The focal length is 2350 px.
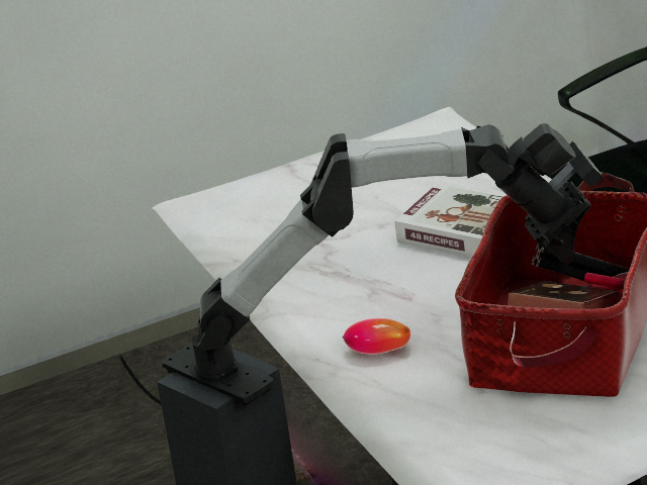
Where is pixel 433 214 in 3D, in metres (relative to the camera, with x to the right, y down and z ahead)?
(0.189, -0.048, 4.051)

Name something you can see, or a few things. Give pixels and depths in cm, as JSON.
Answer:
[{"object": "pink stick", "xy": [607, 281], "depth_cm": 374.5}]

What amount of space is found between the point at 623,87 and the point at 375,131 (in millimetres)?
592

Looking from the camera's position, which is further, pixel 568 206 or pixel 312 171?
pixel 312 171

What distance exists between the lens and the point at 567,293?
365.9cm

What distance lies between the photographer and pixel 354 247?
13.369ft

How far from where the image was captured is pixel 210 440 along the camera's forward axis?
373.4cm

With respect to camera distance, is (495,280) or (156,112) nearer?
(495,280)

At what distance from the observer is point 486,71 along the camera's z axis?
5.41m

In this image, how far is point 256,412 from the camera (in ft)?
12.31

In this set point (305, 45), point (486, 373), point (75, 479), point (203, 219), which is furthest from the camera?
point (305, 45)

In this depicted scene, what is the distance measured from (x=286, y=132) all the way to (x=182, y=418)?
157.4 cm

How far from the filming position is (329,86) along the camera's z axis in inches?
206.38

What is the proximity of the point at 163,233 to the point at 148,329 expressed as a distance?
0.23 m

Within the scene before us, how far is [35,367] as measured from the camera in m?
5.20

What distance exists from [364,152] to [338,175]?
5.5 cm

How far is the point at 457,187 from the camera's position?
162.45 inches

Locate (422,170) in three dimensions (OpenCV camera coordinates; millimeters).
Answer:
(151, -111, 3585)
